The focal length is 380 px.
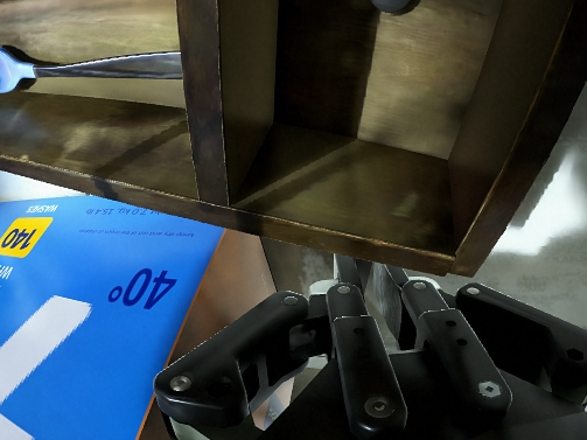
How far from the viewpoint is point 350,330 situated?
0.317 feet

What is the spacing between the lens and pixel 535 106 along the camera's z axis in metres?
0.058

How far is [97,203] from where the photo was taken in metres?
0.180

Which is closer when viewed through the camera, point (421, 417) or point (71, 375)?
point (421, 417)

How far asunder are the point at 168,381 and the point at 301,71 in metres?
0.093

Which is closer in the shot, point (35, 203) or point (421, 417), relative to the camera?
point (421, 417)

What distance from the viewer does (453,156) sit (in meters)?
0.111

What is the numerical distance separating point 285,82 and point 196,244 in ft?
0.221

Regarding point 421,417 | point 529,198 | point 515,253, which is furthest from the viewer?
point 515,253

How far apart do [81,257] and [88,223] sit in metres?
0.024

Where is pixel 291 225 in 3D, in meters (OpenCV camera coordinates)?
(-0.001, 0.001, 0.096)

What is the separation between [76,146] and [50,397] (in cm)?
8.5

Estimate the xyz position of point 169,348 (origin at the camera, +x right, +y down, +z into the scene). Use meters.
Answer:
(-0.038, 0.039, 0.108)

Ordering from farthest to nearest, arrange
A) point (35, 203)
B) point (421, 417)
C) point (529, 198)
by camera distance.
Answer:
point (35, 203) > point (529, 198) > point (421, 417)

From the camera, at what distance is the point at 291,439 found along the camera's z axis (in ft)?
0.230

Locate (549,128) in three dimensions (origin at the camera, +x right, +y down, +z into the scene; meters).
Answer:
(0.049, -0.017, 0.060)

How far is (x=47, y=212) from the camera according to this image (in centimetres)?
18.9

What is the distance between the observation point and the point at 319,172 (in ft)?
0.356

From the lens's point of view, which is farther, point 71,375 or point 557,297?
point 557,297

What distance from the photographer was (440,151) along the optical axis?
116mm

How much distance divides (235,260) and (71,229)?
3.57 inches

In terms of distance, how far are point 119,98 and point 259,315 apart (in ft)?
0.315

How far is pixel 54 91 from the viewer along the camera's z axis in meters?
0.135
